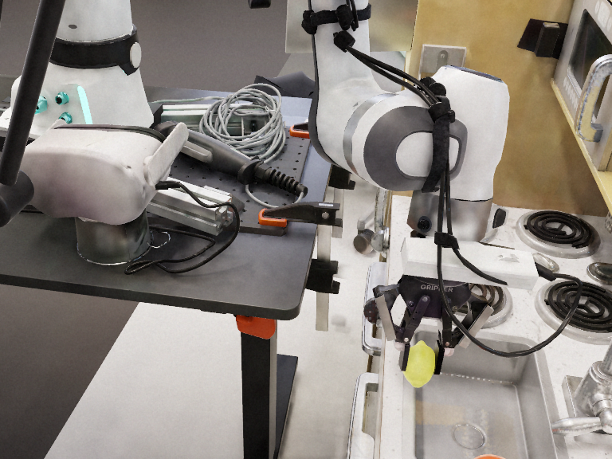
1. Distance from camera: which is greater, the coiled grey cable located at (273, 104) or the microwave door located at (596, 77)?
The farther one is the coiled grey cable.
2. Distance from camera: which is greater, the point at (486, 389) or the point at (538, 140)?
The farther one is the point at (538, 140).
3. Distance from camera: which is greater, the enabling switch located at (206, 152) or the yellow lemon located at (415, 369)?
The farther one is the enabling switch.
